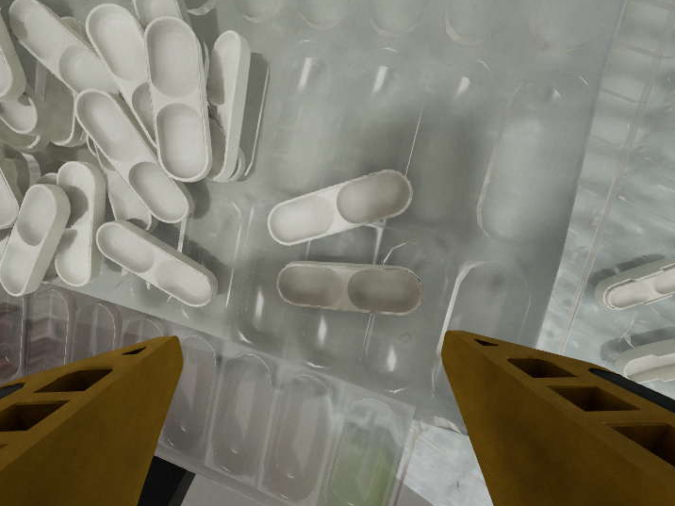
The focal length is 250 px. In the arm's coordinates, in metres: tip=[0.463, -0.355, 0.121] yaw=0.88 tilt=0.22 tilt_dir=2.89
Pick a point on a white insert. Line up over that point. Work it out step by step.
White insert: pixel (379, 299)
Spot straight below the gripper: (320, 297)
Gap right in the picture ≈ 0.027 m
Gap up in the picture ≈ 0.007 m
Picture right, in the arm's axes = (cos(yaw), sin(yaw)) = (cos(0.88), sin(0.88)) = (0.637, 0.771)
Picture up, in the arm's axes = (-sin(yaw), cos(yaw)) = (-0.771, 0.637)
Move = gap right × picture right + gap up × picture up = 0.027 × (0.637, 0.771) + 0.007 × (-0.771, 0.637) = (0.012, 0.025) m
Goal = tip + move = (0.463, -0.355) + (0.012, 0.025) = (0.475, -0.330) m
Distance to move = √(0.012² + 0.025²) = 0.028 m
Lined up before the move (within 0.02 m)? 0.028 ≥ 0.02, so no
